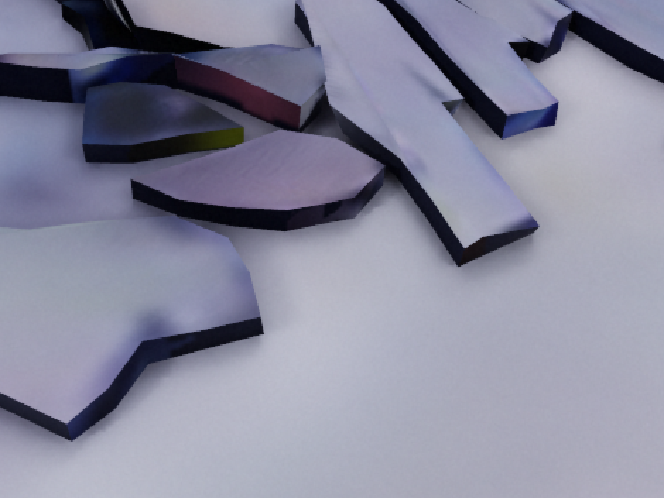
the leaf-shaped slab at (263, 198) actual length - 5.8 in
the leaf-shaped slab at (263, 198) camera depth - 24.1 in
